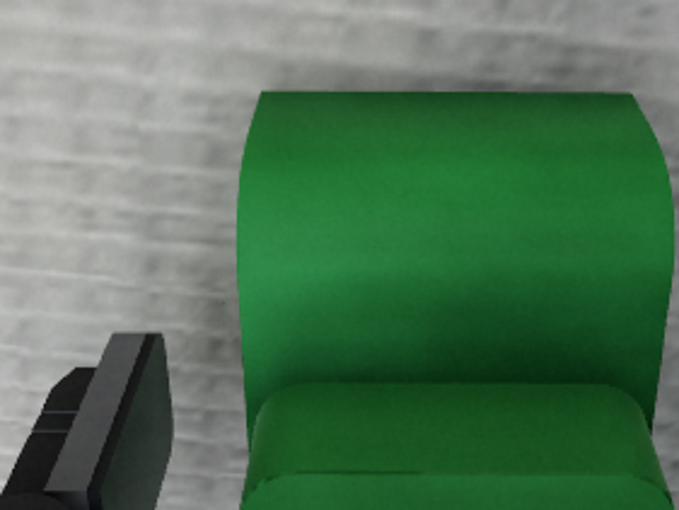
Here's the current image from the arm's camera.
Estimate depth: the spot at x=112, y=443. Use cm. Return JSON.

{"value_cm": 13.8}

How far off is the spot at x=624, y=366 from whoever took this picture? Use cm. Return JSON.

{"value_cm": 16.1}

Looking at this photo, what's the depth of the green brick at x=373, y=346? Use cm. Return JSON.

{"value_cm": 16.2}

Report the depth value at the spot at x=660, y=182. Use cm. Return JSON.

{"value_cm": 15.5}

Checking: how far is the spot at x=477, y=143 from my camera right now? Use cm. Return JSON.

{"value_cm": 16.2}

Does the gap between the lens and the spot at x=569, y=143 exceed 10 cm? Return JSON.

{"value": true}

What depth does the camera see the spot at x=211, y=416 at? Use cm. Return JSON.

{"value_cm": 21.5}

